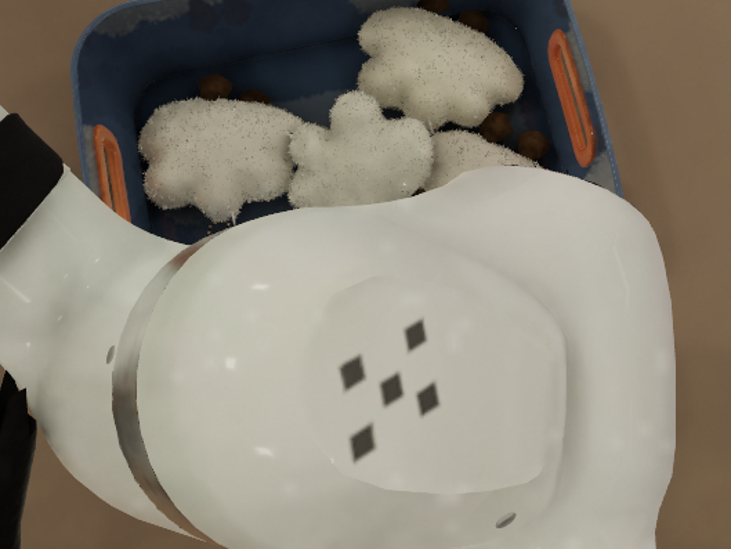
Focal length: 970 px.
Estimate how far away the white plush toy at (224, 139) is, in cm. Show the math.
Actual size ≈ 8.4 cm
Opposite edges: (189, 207), (251, 90)
Size in pixels = sqrt((251 - 189)^2 + (207 - 90)^2) = 132 px
Depth = focal length * actual size / size in pixels = 970 * 8.4 / 132 = 61.7 cm
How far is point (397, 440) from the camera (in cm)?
23.1
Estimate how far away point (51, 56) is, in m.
0.639
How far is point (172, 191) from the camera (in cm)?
57.0
